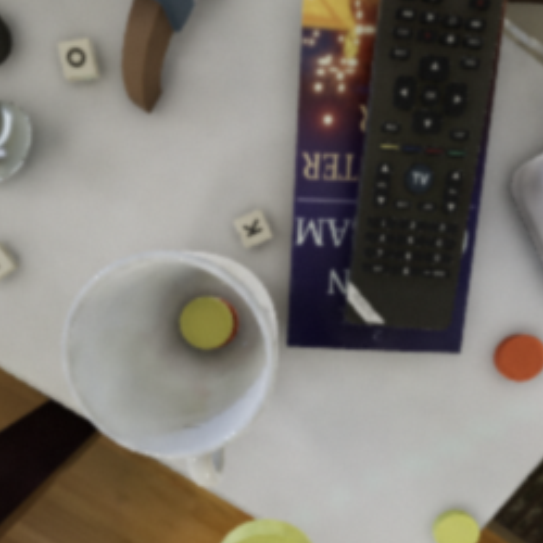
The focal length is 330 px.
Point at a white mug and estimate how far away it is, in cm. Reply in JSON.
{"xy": [124, 313], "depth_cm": 16.8}
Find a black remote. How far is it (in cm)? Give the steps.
Location: (413, 103)
Edge pixels: (362, 144), (477, 157)
Size in the image = sqrt((477 - 362)^2 + (157 - 144)^2) = 116 px
Physical size ≈ 5.5 cm
Depth = focal length * physical size / size in the image = 330 * 5.5 / 116 = 15.6 cm
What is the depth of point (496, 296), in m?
0.223
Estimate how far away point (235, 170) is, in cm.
21.1
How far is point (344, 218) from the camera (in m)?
0.186
